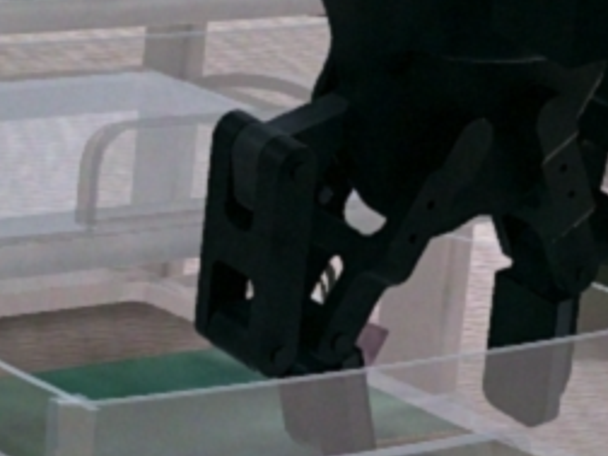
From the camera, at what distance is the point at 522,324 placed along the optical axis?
947 mm

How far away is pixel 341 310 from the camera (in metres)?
0.88

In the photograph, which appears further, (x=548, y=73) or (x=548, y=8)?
(x=548, y=73)

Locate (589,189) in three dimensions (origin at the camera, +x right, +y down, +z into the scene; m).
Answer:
(0.071, -0.010, 0.918)

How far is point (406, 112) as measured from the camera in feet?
2.86

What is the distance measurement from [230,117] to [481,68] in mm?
63

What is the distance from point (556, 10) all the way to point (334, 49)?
88 millimetres

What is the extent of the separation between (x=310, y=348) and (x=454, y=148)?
5.9cm

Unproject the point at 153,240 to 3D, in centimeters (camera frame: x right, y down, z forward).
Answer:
(-3.8, 0.3, 93.1)

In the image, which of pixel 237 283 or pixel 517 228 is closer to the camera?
pixel 237 283

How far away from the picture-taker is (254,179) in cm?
85.7

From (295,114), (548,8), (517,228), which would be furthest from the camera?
(517,228)

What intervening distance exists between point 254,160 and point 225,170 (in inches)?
0.45

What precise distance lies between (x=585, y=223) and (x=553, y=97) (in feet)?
0.17

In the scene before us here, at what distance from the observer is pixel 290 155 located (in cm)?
84.9

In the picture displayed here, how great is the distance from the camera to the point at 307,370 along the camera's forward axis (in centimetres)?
88.9

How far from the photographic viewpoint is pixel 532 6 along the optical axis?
2.636ft

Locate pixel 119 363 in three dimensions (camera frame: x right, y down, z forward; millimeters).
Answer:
(-50, 37, 1006)

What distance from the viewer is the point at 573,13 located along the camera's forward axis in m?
0.79

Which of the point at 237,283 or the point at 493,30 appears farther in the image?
the point at 237,283

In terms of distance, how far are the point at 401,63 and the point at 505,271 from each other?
0.10 m

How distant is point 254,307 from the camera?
2.841 ft

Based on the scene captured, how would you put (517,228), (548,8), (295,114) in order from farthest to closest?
1. (517,228)
2. (295,114)
3. (548,8)
